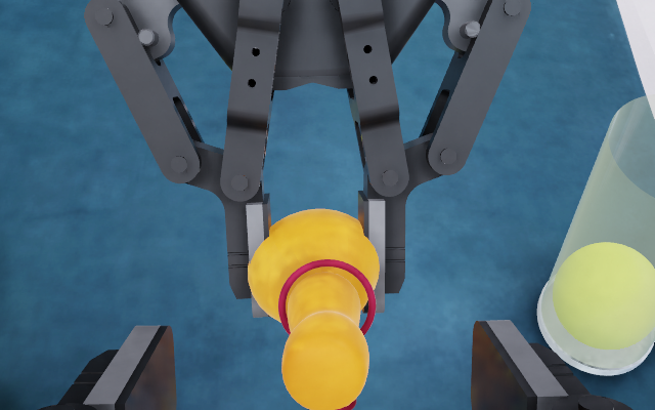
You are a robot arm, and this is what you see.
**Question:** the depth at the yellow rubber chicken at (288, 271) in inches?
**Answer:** About 8.4 inches

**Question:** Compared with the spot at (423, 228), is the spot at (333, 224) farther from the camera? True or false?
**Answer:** False

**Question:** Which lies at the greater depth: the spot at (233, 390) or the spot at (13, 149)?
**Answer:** The spot at (13, 149)

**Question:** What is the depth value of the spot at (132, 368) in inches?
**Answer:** About 5.0 inches

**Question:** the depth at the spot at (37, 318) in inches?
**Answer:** About 18.5 inches

